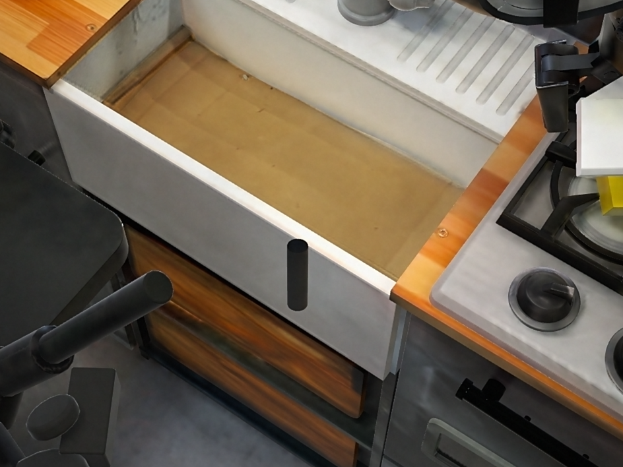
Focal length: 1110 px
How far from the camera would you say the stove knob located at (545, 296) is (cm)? 74.8 centimetres
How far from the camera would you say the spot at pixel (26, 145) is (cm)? 104.5 centimetres
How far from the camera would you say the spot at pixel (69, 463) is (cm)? 44.5 centimetres
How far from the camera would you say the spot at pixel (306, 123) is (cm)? 97.5 centimetres
